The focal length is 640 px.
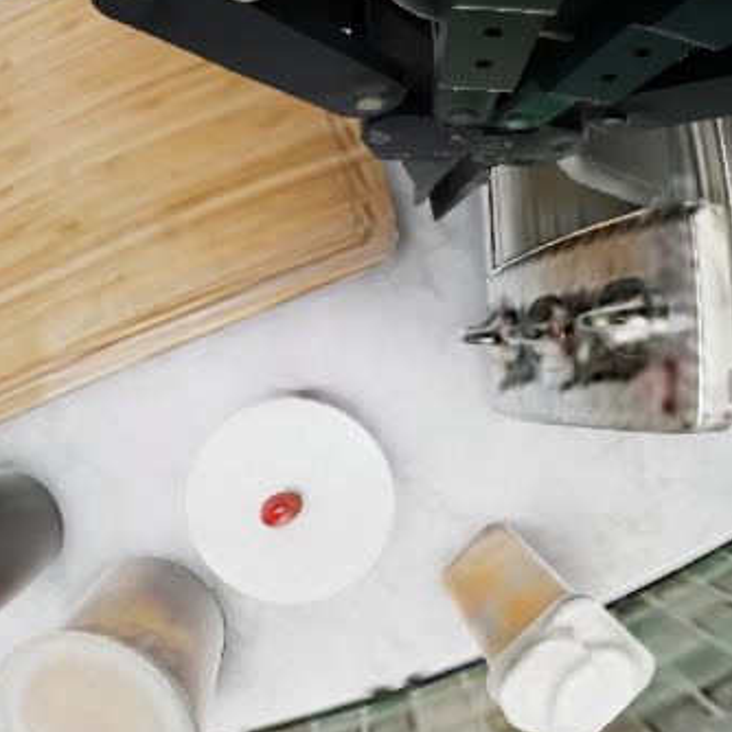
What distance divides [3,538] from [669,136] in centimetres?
35.3

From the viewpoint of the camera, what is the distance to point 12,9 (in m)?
0.367

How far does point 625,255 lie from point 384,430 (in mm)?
205

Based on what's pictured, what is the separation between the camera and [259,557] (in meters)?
0.330

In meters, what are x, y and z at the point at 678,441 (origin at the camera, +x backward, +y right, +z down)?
(-0.411, 0.218, 0.052)

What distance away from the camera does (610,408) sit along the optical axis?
24.0cm

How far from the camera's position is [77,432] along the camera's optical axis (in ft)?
1.255

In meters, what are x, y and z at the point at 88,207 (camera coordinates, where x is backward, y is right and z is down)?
(-0.367, -0.172, -0.100)

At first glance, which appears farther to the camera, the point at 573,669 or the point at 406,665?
the point at 406,665

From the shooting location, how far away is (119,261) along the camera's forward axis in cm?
36.7

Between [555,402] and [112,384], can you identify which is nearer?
[555,402]

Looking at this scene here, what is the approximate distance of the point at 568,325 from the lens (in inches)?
10.35

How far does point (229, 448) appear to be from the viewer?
0.330 meters

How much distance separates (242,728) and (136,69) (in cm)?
44.9

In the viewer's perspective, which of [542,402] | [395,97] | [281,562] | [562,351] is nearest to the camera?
[395,97]

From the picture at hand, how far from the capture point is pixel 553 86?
90 mm

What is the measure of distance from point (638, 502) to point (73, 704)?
14.36 inches
